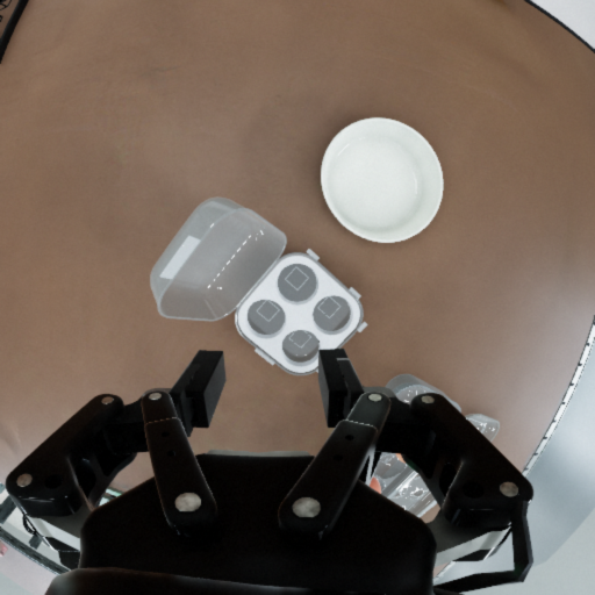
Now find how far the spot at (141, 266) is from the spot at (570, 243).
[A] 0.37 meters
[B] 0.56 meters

[B]

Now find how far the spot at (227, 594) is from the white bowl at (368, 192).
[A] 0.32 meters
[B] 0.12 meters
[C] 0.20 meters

[A]

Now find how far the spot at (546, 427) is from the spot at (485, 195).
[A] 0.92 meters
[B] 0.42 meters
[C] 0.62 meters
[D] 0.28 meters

[B]

